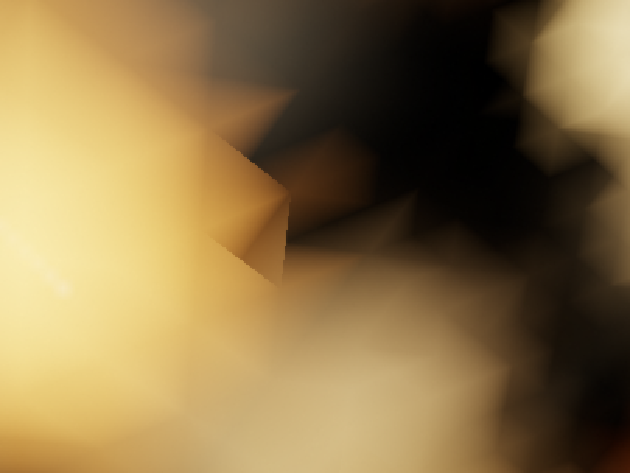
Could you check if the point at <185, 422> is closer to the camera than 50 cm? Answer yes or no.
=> no
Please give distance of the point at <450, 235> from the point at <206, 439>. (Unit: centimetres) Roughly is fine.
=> about 26 cm
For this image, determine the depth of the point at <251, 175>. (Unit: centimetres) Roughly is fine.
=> about 103 cm
